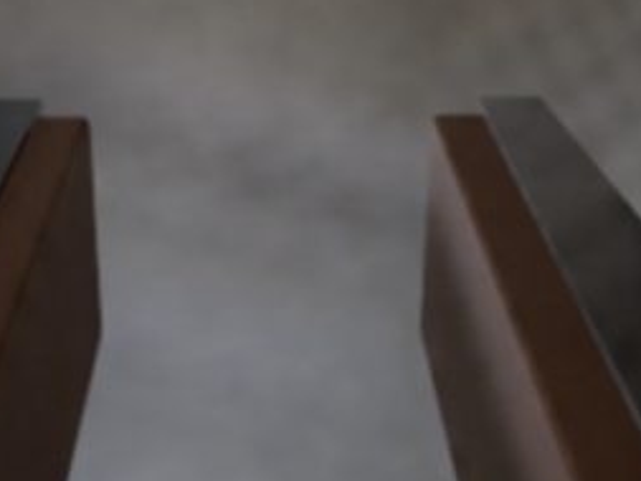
Question: how far away is the point at [586, 353] from the point at [135, 39]
(in centimetres) No need to be exact. Answer in JSON.
Answer: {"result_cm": 13}

Question: The point at [330, 294] vs the point at [586, 353], which is nearer the lens? Answer in JSON.
Answer: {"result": "point at [586, 353]"}

Question: Pick the farther one: the point at [143, 13] or the point at [74, 388]. Answer in JSON.
Answer: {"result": "point at [143, 13]"}

Question: Work out how far the point at [406, 335] is from the camera's viewpoint. (in centimetres) No need to be exact. Answer in JSON.
Answer: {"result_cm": 18}

Question: Looking at this photo, what's the depth of the point at [135, 39] (centimetres)? No need to be exact. Answer in JSON.
Answer: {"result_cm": 17}

Question: I need the actual distance from the point at [323, 188] to the point at [143, 13], not the on-screen one. (in centimetres) No need to be exact. Answer in JSON.
Answer: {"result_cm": 3}

Question: Find the distance between the point at [323, 188] and the camera. (in centimetres) No need to be exact. Answer in JSON.
Answer: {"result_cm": 18}

